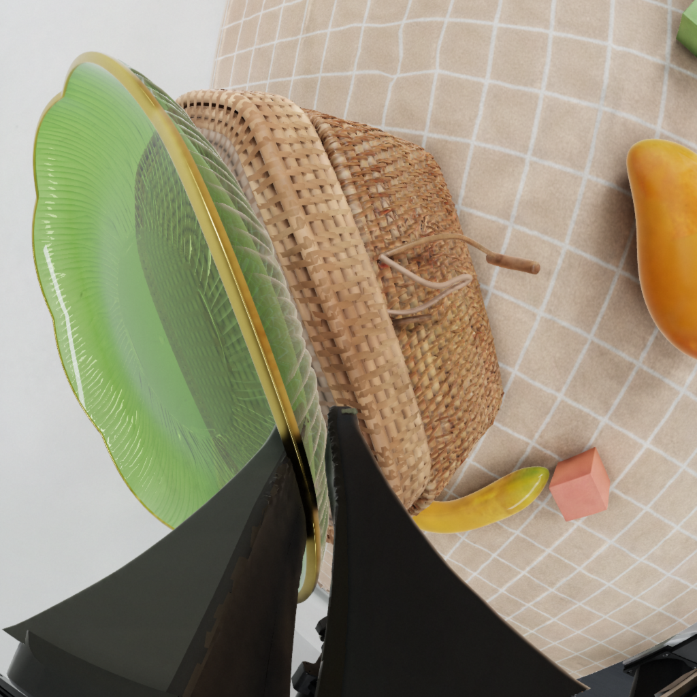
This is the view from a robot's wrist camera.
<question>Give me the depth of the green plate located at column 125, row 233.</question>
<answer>About 0.136 meters</answer>
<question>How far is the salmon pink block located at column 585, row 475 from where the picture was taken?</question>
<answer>About 0.184 meters</answer>
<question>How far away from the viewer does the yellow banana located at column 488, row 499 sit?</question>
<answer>About 0.243 meters</answer>
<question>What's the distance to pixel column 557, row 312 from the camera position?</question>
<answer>About 0.201 meters</answer>
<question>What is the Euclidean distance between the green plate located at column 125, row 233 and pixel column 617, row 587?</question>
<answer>About 0.459 meters</answer>
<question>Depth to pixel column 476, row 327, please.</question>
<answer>About 0.214 meters</answer>
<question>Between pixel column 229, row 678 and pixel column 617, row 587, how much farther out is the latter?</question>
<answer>About 0.182 meters</answer>
